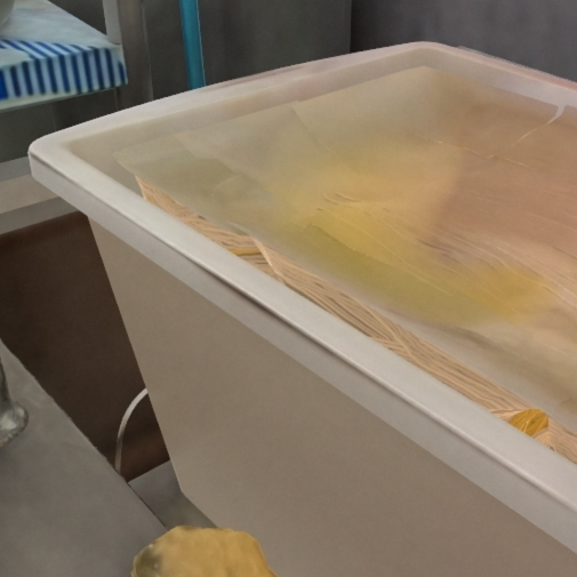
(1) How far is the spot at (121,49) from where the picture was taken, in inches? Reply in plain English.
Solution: Its depth is about 30.5 inches.
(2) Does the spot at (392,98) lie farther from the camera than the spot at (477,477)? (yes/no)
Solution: yes
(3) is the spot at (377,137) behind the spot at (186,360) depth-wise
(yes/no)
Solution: yes
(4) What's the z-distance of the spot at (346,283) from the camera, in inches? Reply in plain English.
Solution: About 15.6 inches.
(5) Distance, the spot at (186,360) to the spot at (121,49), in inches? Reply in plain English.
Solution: That's roughly 15.8 inches.
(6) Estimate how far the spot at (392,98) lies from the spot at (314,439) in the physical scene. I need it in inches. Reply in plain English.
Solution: About 13.0 inches apart.
